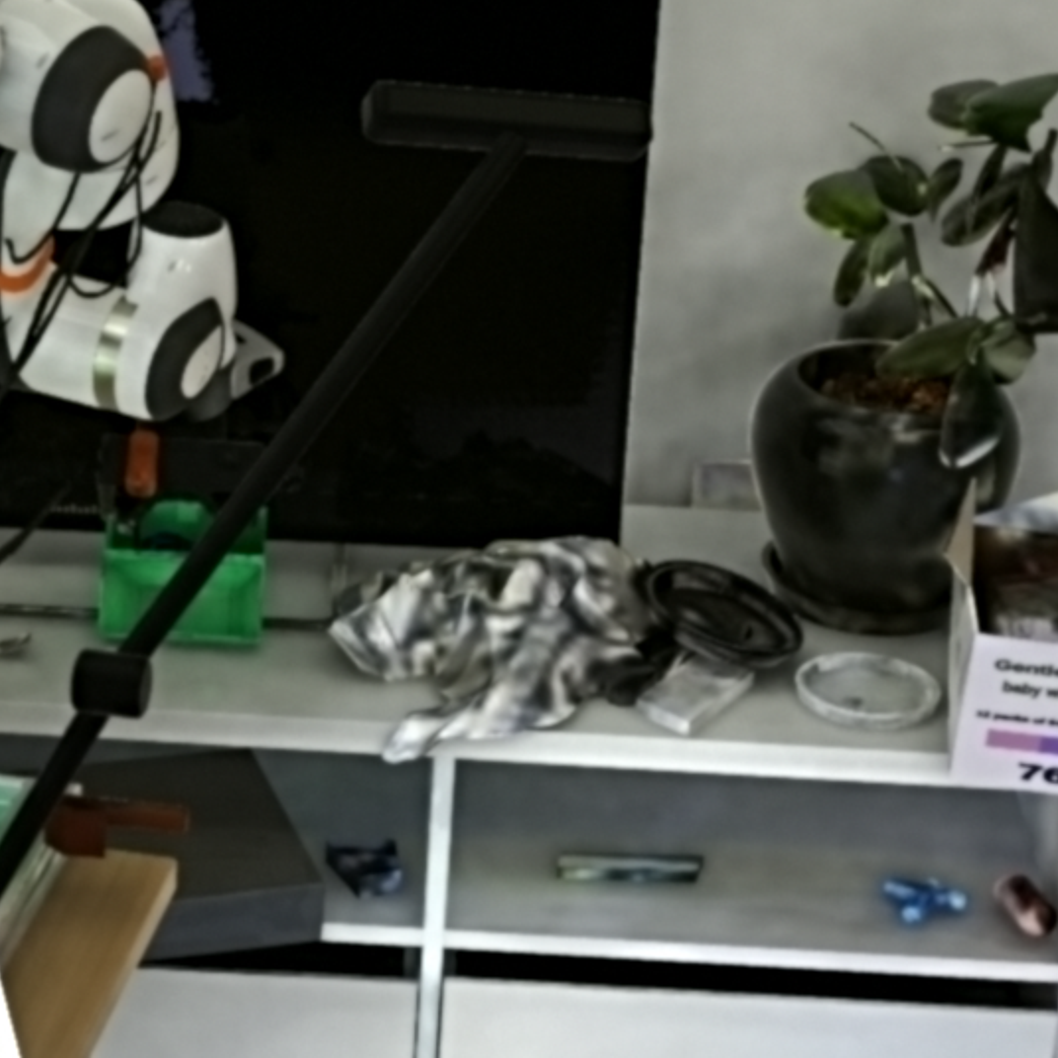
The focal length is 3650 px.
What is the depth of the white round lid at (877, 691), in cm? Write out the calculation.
Real size ≈ 11.9 cm
Edges: (795, 681), (939, 699)
Apparent size = √((939 - 795)² + (699 - 681)²) = 145 px
Distance = focal length · real size / apparent size = 3650 · 11.9 / 145 = 299.6 cm
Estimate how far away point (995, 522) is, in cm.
305.9
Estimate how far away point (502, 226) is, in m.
3.06
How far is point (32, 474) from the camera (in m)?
3.15
